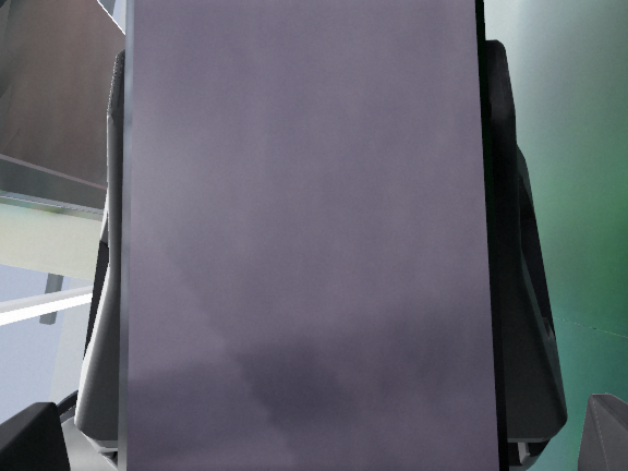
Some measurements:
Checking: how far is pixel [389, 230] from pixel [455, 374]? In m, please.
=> Roughly 0.021m.
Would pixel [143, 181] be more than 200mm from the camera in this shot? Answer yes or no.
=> No.
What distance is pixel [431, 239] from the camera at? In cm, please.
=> Somewhere near 11.5cm.
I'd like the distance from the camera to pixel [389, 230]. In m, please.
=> Close to 0.116m.
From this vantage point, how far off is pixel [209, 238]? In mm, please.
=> Looks like 116mm.
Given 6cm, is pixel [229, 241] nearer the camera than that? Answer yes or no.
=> No.
